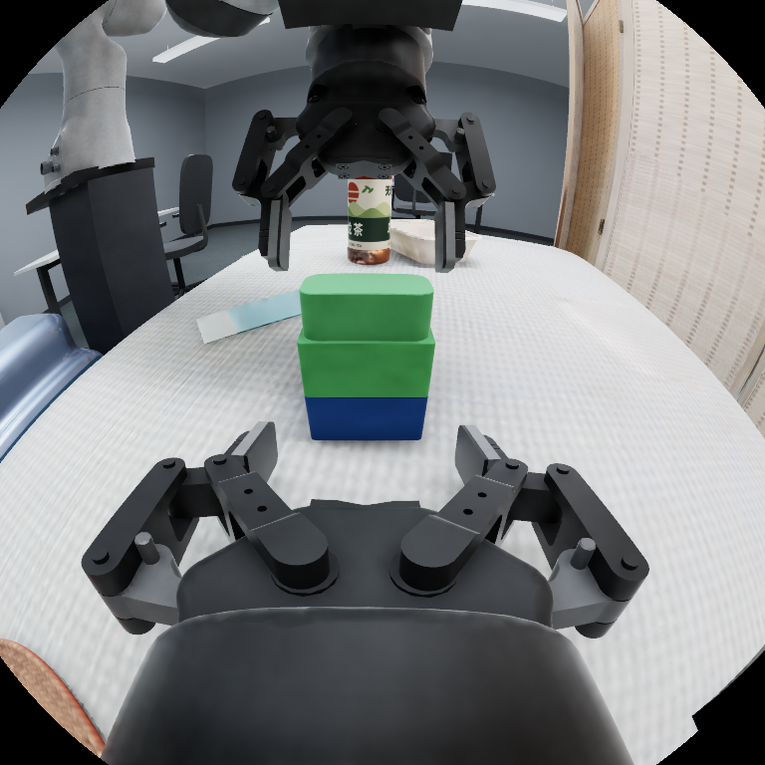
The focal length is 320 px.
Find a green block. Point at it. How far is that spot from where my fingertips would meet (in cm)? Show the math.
Where the fingertips would meet: at (366, 437), depth: about 15.4 cm
Green block: at (356, 346), depth: about 14.4 cm
Ahead = object depth - fingertip depth = 14.4 - 15.4 = -1.0 cm
Right of the fingertips: about -0.4 cm
Down from the fingertips: about -4.3 cm
Distance = sqrt(ahead^2 + right^2 + down^2) = sqrt((-1.0)^2 + (-0.4)^2 + (-4.3)^2) = 4.4 cm
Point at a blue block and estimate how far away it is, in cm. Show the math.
Pixel: (377, 426)
Opposite edges: (308, 418), (424, 418)
Apparent size = 424 - 308 = 116 px
True size: about 6.2 cm
Depth = focal length * true size / apparent size = 320 * 6.2 / 116 = 17.1 cm
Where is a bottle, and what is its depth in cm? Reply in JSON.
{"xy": [377, 218], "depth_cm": 41.1}
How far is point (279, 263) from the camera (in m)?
0.156
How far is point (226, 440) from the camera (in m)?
0.176
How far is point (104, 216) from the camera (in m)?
0.299
